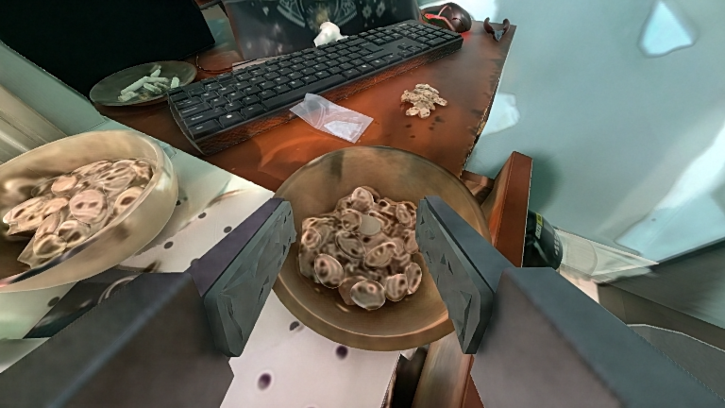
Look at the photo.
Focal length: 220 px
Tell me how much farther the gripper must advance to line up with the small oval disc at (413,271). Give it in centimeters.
2.1 centimeters
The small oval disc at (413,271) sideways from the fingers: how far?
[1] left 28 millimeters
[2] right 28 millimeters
2
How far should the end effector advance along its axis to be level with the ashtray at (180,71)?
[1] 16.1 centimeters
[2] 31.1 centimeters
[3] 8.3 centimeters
2
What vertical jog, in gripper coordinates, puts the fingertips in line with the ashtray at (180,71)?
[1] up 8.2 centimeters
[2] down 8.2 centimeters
1
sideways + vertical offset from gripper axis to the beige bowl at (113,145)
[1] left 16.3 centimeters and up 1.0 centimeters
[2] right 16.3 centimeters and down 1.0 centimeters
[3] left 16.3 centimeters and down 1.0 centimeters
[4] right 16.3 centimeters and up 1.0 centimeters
1
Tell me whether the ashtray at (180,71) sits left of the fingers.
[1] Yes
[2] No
1
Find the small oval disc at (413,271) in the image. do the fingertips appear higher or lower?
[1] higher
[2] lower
1
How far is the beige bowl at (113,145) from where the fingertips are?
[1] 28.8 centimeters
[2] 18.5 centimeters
2
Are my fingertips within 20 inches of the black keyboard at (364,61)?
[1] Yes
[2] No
1
